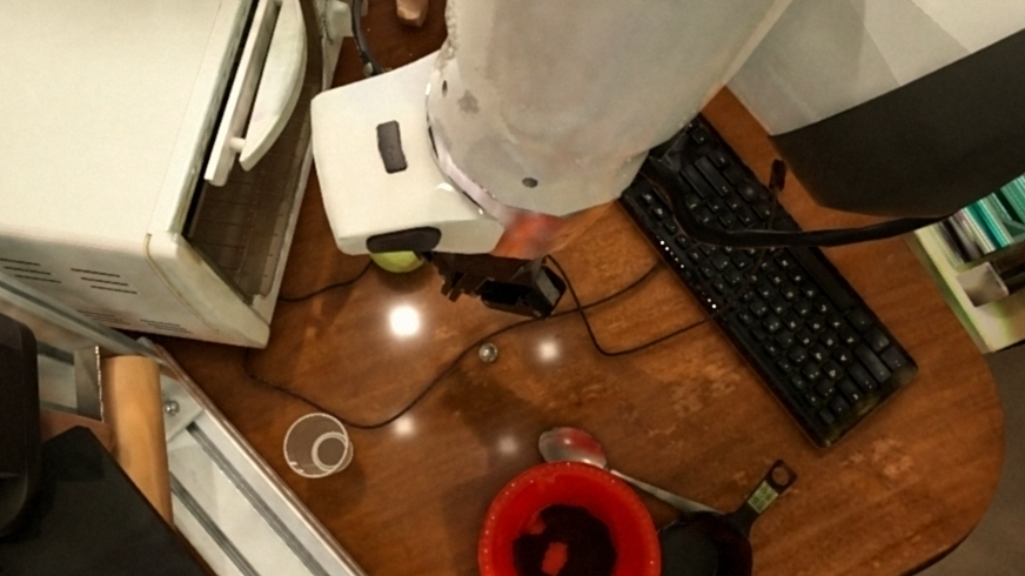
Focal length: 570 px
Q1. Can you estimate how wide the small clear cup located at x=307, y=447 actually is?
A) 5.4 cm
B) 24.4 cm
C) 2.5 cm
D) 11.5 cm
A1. A

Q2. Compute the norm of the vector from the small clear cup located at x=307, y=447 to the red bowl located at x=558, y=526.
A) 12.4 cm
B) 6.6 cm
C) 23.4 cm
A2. C

